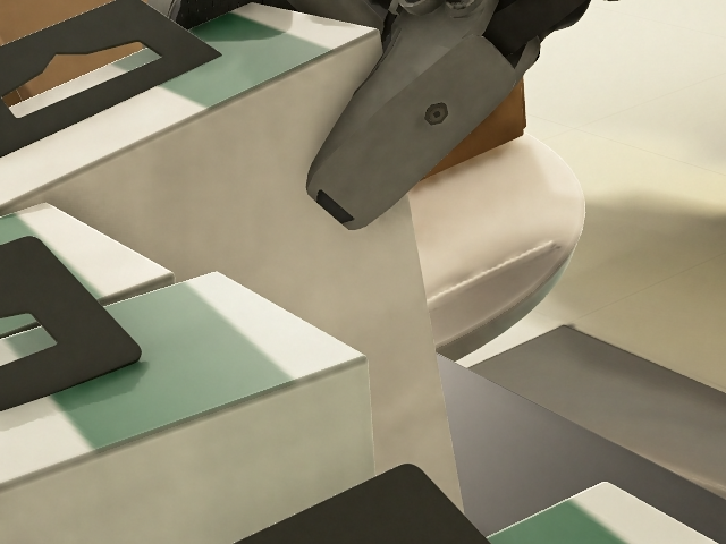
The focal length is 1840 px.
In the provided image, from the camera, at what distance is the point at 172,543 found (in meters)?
0.244

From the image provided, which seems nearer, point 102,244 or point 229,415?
point 229,415

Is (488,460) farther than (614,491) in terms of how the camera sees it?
Yes

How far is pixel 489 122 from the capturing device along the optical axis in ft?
4.529

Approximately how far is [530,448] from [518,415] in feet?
0.067

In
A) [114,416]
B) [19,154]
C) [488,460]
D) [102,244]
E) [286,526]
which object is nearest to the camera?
[286,526]

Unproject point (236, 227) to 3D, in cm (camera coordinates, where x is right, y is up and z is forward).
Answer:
(-2.4, 0.9, 35.1)

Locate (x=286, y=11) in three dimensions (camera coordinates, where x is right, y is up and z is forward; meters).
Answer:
(-0.016, 0.054, 0.379)

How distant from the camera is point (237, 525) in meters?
0.250

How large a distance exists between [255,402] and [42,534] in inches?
1.31

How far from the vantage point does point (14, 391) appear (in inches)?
9.80

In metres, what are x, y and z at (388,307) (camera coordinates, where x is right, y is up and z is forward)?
(0.005, -0.007, 0.382)

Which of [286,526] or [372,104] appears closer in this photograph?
[286,526]

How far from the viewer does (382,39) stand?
0.415 metres

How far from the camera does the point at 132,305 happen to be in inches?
10.89

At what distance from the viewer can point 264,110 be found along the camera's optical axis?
34.8 centimetres

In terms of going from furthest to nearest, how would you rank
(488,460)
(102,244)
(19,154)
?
(488,460), (19,154), (102,244)

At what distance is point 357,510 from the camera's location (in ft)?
0.631

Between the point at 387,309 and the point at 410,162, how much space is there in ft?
0.113

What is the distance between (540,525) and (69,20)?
189 mm

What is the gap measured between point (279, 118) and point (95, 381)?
109 mm

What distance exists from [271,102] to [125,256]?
2.56 inches

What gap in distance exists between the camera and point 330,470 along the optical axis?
10.10 inches
